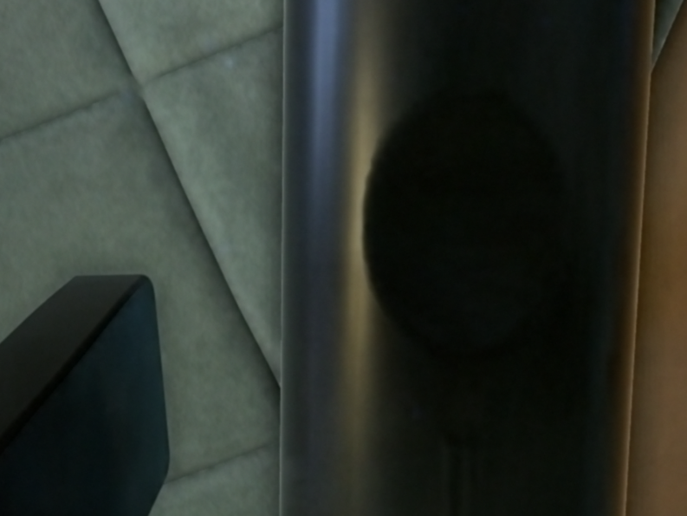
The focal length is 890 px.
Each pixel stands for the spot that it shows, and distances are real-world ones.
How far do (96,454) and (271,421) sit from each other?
51 millimetres

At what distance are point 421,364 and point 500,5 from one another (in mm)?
38

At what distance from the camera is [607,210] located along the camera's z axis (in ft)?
0.31

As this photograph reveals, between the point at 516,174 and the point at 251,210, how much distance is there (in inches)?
1.53

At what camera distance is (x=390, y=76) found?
91 mm

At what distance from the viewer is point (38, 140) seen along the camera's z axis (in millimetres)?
118

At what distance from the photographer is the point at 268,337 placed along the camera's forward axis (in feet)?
0.39

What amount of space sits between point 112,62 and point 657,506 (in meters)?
0.10

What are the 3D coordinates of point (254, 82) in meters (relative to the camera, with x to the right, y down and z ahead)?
(-0.011, -0.022, 0.114)

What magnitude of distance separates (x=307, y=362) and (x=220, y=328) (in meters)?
0.02

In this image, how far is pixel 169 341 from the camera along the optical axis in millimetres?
120

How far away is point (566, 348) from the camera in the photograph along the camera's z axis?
0.10 metres

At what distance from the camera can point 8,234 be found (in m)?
0.12

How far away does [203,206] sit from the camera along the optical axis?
11.8 centimetres

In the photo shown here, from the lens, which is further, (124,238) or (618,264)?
(124,238)

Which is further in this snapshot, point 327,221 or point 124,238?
point 124,238

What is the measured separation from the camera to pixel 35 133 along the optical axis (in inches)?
4.67

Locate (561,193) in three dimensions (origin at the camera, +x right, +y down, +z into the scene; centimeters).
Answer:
(2.3, -0.7, 9.2)

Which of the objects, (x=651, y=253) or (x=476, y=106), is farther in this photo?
(x=651, y=253)

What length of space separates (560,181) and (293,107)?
3.1 cm

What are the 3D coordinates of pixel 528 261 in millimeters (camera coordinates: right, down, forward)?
(20, 0, 94)
